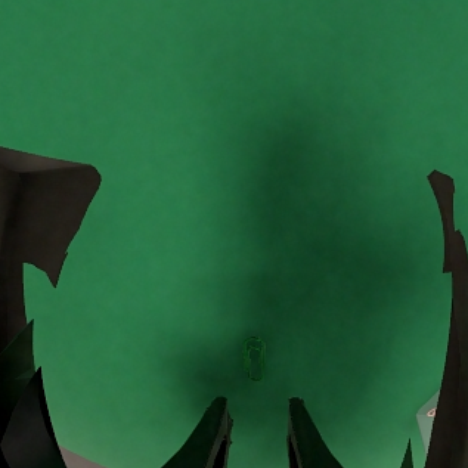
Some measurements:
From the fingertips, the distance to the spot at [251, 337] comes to 28 mm.
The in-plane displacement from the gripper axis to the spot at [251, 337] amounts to 3 mm left and 22 mm up.
